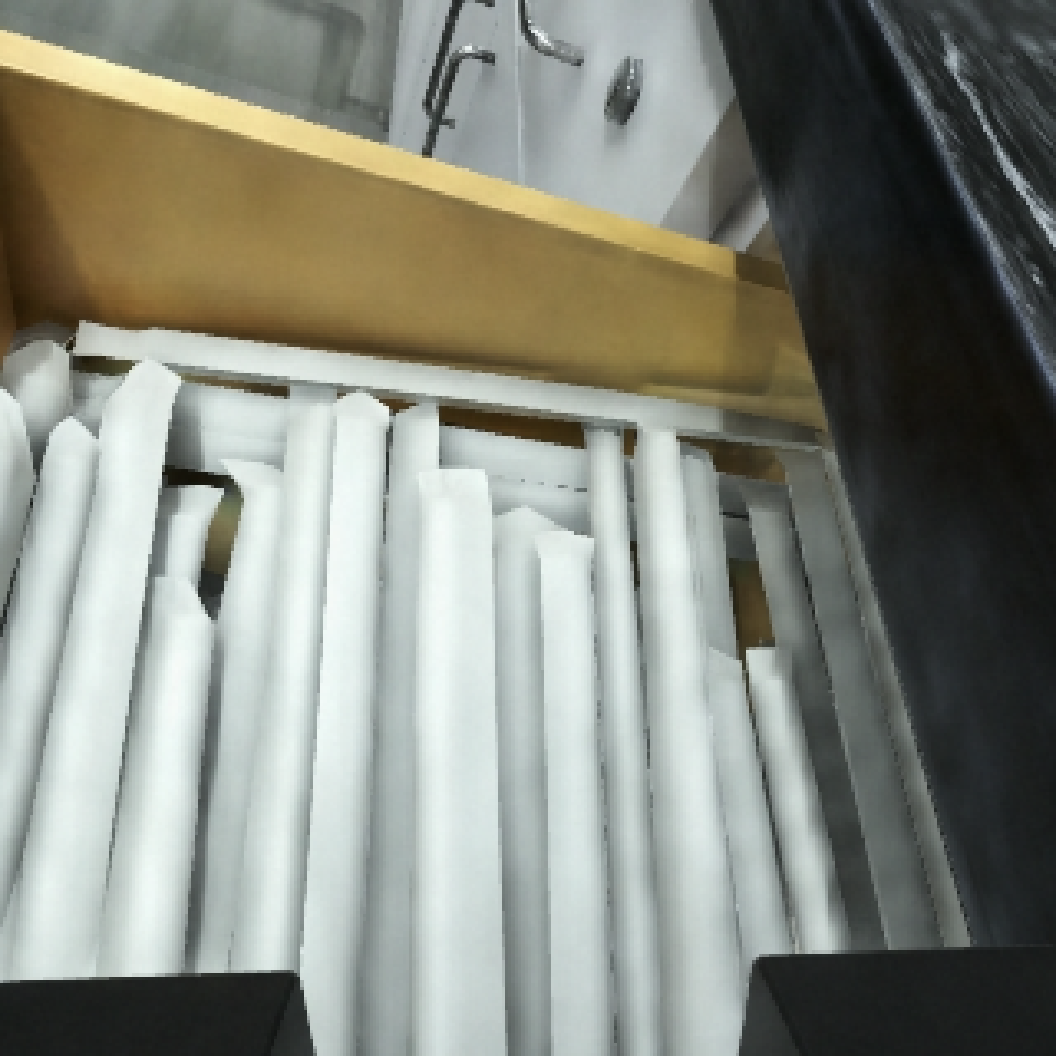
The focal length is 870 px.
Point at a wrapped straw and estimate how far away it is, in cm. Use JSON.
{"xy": [443, 968], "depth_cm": 16.0}
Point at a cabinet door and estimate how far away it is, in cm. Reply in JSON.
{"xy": [493, 103], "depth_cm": 57.9}
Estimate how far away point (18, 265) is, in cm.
22.8
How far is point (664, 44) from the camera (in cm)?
29.9
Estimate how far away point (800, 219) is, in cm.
18.3
